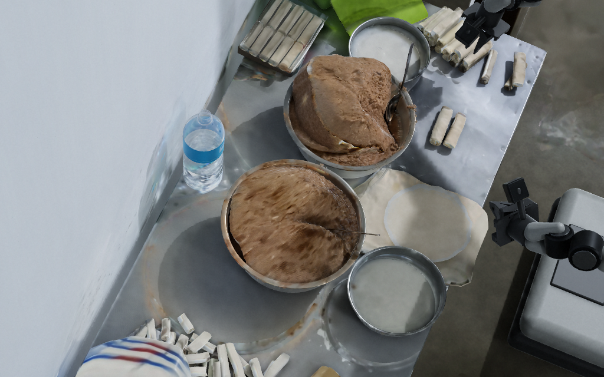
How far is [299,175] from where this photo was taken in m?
2.494

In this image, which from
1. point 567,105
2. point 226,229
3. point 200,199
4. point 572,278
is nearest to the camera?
point 226,229

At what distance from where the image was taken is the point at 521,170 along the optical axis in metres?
3.503

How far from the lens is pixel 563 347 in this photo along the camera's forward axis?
3046 millimetres

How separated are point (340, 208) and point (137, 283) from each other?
46.3 centimetres

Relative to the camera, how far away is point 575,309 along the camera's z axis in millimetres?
3062

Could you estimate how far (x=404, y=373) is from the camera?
2.476 metres

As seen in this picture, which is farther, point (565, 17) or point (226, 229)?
point (565, 17)

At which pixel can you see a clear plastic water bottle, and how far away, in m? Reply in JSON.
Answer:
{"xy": [203, 138], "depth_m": 2.451}

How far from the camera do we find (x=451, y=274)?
8.497ft

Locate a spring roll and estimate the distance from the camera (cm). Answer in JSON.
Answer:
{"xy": [452, 144], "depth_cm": 274.2}

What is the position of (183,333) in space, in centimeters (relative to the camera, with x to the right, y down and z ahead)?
(-24.9, 30.6, 247.1)

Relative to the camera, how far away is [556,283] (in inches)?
121.56

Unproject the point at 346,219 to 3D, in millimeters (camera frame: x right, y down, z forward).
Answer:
(95, 66, 2504)

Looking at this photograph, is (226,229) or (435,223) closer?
(226,229)

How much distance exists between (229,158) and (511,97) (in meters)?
0.709

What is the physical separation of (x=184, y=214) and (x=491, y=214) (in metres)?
1.146

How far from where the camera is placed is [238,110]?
108.65 inches

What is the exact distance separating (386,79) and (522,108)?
0.394 m
